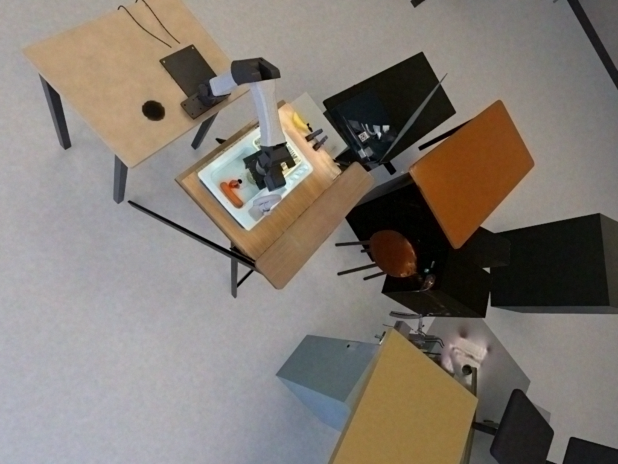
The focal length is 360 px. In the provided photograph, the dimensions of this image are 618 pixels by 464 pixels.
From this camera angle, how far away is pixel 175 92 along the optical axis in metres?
1.325

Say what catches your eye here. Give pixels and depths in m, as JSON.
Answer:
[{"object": "gray faucet", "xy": [266, 209], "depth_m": 1.255}, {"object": "stool", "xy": [401, 264], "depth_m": 2.074}]

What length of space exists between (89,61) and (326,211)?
96.6 cm

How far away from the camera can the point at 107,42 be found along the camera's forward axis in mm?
1241

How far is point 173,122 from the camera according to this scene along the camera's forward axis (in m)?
1.301

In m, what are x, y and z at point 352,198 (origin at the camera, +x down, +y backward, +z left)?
(-0.139, -1.487, -0.179)

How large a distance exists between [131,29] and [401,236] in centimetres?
162.7

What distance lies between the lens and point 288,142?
1.392m

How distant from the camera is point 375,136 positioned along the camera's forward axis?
1.803m

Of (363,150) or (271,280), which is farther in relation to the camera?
(363,150)

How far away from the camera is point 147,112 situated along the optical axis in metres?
1.264

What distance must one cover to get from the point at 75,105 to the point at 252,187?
2.047 feet

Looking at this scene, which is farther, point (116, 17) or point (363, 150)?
point (363, 150)

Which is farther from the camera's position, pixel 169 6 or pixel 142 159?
pixel 169 6

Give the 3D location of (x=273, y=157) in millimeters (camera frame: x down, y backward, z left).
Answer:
(-224, -1078, 106)

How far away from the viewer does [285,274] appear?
4.192 ft

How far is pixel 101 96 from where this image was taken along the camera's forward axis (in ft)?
3.936

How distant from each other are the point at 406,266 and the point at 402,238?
16.4cm
